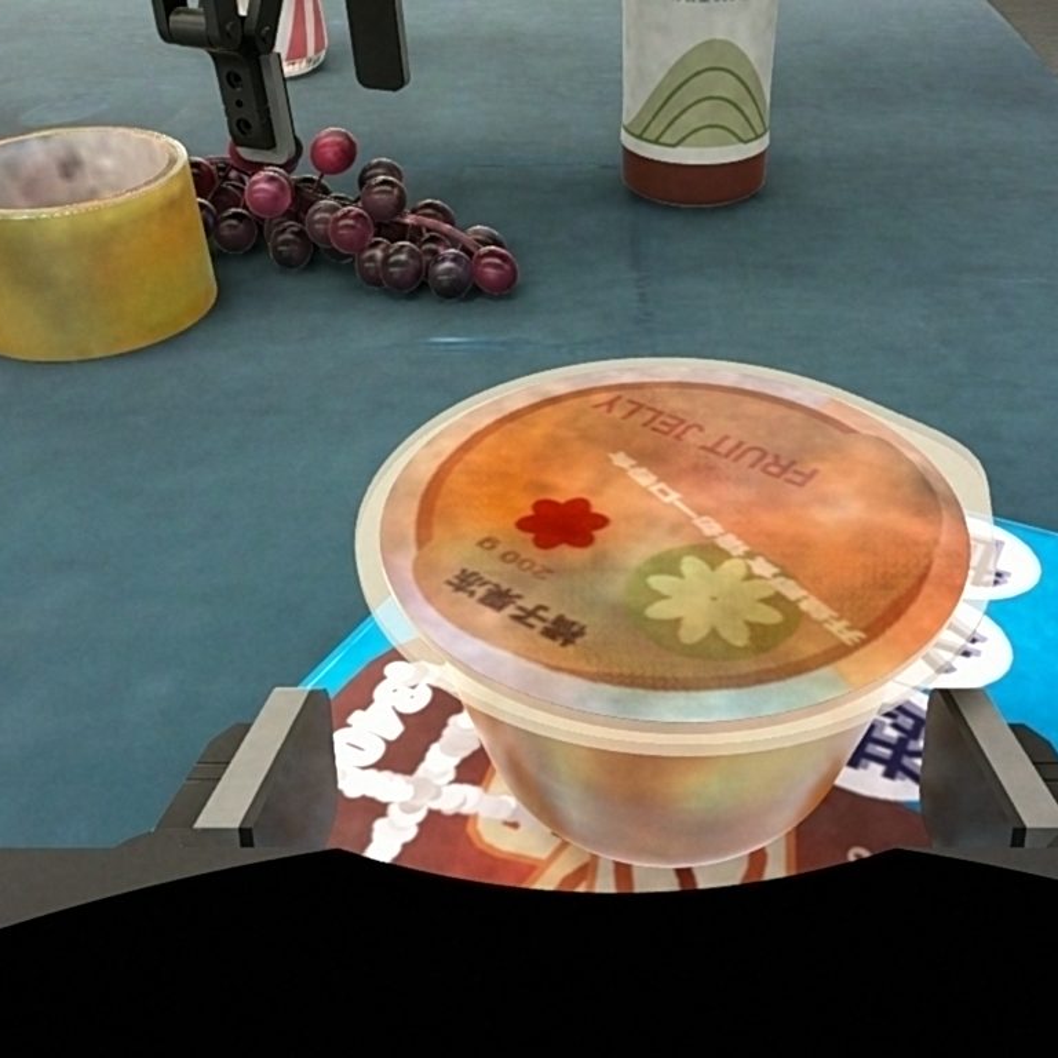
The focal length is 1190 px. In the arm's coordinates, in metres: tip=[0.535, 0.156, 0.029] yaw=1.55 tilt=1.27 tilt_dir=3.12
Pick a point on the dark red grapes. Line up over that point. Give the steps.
Dark red grapes: at (227, 201)
Where the gripper would land: (627, 837)
Offset right in the picture ≈ -0.165 m
Offset up in the picture ≈ 0.358 m
Picture right, in the arm's axes = (cos(yaw), sin(yaw)) = (cos(1.55), sin(1.55)) = (0.021, 1.000)
Picture up, in the arm's axes = (-sin(yaw), cos(yaw)) = (-1.000, 0.021)
Move = offset right × picture right + offset up × picture up = -0.165 × (0.021, 1.000) + 0.358 × (-1.000, 0.021) = (-0.361, -0.157) m
Goal = tip + move = (0.535, 0.156) + (-0.361, -0.157) = (0.174, -0.001) m
Distance to move = √((-0.361)² + (-0.157)²) = 0.394 m
Lined up before moving (within 0.02 m)? 0.394 ≥ 0.02, so no
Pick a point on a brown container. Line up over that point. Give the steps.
Brown container: at (708, 150)
Where the gripper would land: (627, 837)
Offset right in the picture ≈ 0.038 m
Offset up in the picture ≈ 0.389 m
Picture right, in the arm's axes = (cos(yaw), sin(yaw)) = (cos(1.55), sin(1.55)) = (0.021, 1.000)
Picture up, in the arm's axes = (-sin(yaw), cos(yaw)) = (-1.000, 0.021)
Move = offset right × picture right + offset up × picture up = 0.038 × (0.021, 1.000) + 0.389 × (-1.000, 0.021) = (-0.388, 0.046) m
Goal = tip + move = (0.535, 0.156) + (-0.388, 0.046) = (0.147, 0.202) m
Distance to move = √((-0.388)² + 0.046²) = 0.391 m
Lined up before moving (within 0.02 m)? 0.391 ≥ 0.02, so no
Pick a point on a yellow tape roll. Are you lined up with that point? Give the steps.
Yellow tape roll: at (137, 273)
Where the gripper would land: (627, 837)
Offset right in the picture ≈ -0.170 m
Offset up in the picture ≈ 0.263 m
Picture right, in the arm's axes = (cos(yaw), sin(yaw)) = (cos(1.55), sin(1.55)) = (0.021, 1.000)
Picture up, in the arm's axes = (-sin(yaw), cos(yaw)) = (-1.000, 0.021)
Move = offset right × picture right + offset up × picture up = -0.170 × (0.021, 1.000) + 0.263 × (-1.000, 0.021) = (-0.267, -0.164) m
Goal = tip + move = (0.535, 0.156) + (-0.267, -0.164) = (0.268, -0.008) m
Distance to move = √((-0.267)² + (-0.164)²) = 0.313 m
Lined up (within 0.02 m)? 0.313 ≥ 0.02, so no
